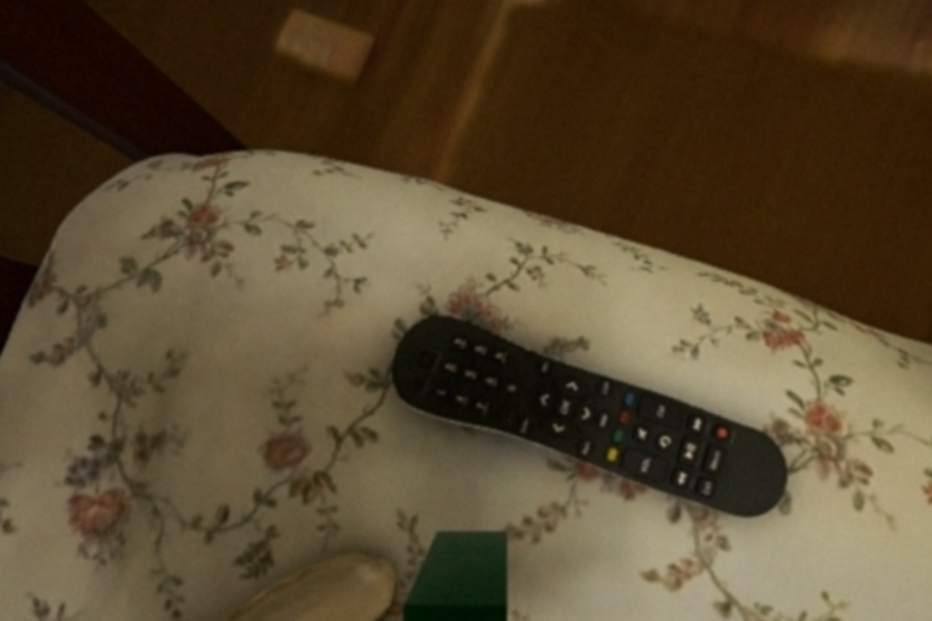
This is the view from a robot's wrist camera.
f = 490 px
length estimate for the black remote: 19.3 cm
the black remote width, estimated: 4.2 cm
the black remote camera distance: 23.5 cm
